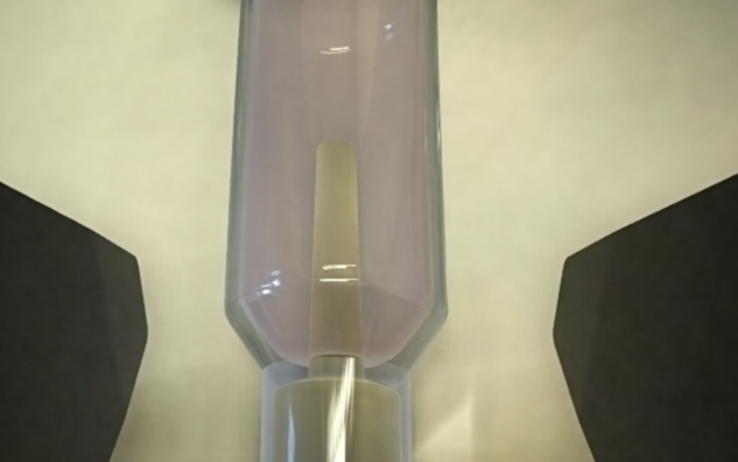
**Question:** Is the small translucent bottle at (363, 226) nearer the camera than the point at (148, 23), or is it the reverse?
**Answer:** the small translucent bottle at (363, 226)

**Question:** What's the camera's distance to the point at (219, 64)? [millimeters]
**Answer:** roughly 160 mm

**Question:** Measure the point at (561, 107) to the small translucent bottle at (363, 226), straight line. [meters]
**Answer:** roughly 0.060 m

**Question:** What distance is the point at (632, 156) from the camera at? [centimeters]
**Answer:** roughly 15.8 cm

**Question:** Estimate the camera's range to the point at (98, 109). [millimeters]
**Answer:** roughly 154 mm

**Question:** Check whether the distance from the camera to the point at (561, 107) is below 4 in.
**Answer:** nope

